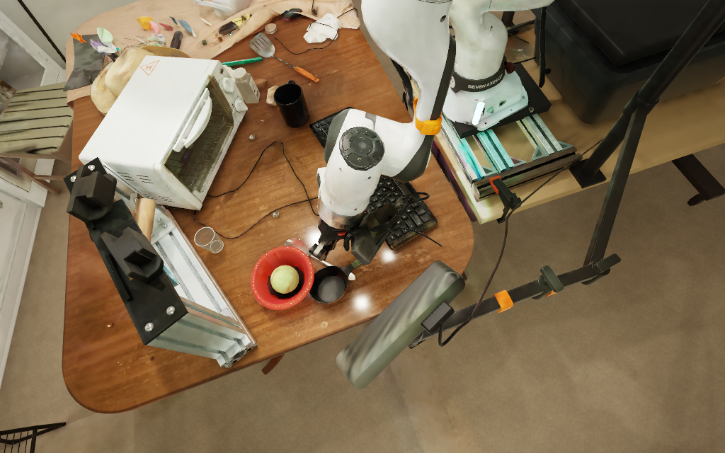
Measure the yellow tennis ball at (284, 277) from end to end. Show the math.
Physical span ≈ 6.3 cm
Edge pixels: (284, 265), (284, 293)
Apparent span = 293 - 265 = 28 px
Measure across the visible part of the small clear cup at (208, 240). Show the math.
Physical span ≈ 7.4 cm
Edge pixels: (198, 230), (219, 251)
Apparent span = √((219 - 198)² + (251 - 230)²) = 30 px
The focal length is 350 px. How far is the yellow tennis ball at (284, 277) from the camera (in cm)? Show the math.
Depth = focal length × physical span / apparent span = 350 × 6.3 / 28 = 78.8 cm
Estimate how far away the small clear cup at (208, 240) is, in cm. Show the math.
Depth = focal length × physical span / apparent span = 350 × 7.4 / 30 = 86.3 cm
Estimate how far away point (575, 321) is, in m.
1.45
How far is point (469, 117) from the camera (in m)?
0.92
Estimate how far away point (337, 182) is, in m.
0.54
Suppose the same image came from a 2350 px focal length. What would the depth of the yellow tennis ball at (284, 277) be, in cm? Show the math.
Depth = focal length × physical span / apparent span = 2350 × 6.3 / 28 = 528.8 cm
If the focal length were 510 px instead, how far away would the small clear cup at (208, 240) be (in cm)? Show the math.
Depth = focal length × physical span / apparent span = 510 × 7.4 / 30 = 125.8 cm
